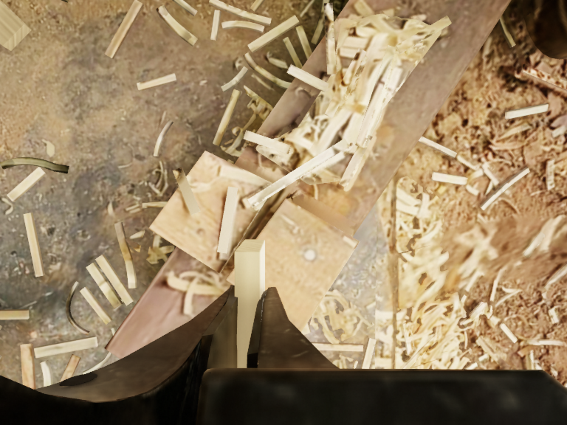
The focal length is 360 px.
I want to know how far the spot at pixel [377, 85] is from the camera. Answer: roughly 180 mm
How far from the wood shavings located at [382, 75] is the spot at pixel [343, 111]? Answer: roughly 25 mm
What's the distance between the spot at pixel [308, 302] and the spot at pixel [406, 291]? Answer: roughly 180 mm
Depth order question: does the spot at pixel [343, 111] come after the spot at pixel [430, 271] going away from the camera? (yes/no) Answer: no
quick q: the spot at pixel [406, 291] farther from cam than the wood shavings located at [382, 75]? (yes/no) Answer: yes
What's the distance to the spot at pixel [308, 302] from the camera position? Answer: roughly 172 mm
